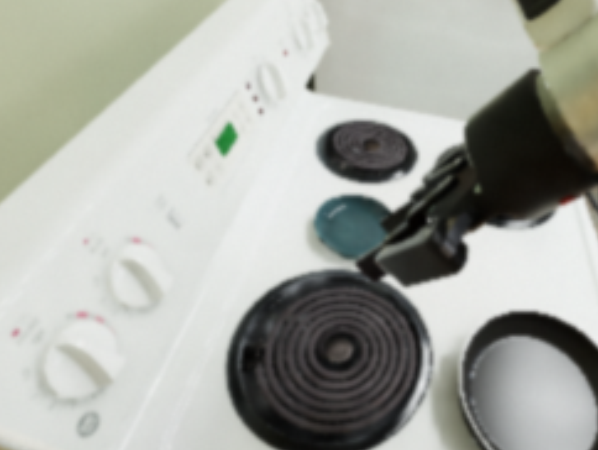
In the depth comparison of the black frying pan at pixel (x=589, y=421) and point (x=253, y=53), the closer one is the black frying pan at pixel (x=589, y=421).
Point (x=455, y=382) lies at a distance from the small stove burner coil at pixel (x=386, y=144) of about 472 millimetres.
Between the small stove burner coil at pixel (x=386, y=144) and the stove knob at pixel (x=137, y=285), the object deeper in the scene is the small stove burner coil.
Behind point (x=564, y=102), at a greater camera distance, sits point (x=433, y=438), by 283 millimetres.
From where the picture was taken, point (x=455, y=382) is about 485 millimetres away.
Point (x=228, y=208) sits 522 millimetres from the camera.
